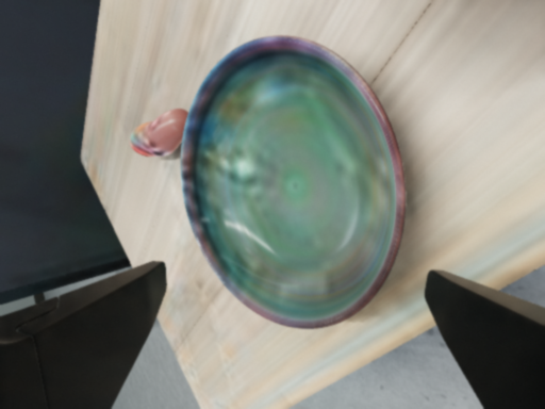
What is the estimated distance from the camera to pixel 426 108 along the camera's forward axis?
0.639ft

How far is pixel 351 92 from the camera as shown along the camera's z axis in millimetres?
191

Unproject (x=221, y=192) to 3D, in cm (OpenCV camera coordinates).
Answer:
(-4.9, -1.2, 31.1)

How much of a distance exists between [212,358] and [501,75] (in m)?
0.425

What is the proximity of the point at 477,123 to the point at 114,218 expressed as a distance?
586 millimetres

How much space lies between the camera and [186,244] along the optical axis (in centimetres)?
42.3

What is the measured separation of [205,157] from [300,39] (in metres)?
0.147

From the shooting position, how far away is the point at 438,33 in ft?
0.604

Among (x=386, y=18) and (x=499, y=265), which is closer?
(x=499, y=265)

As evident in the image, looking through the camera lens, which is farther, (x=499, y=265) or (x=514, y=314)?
(x=499, y=265)

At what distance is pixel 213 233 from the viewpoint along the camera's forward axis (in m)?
0.308

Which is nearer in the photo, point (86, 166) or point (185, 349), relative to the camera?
point (185, 349)

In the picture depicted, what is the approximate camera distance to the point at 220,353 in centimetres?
40.7

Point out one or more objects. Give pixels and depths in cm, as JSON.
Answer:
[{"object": "green bowl", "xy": [268, 181], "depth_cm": 28.5}]

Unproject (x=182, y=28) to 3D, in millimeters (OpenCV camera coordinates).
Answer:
(-99, -195, 353)

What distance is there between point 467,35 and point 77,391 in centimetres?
22.5

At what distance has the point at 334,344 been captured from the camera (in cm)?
27.5

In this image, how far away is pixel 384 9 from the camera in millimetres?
202
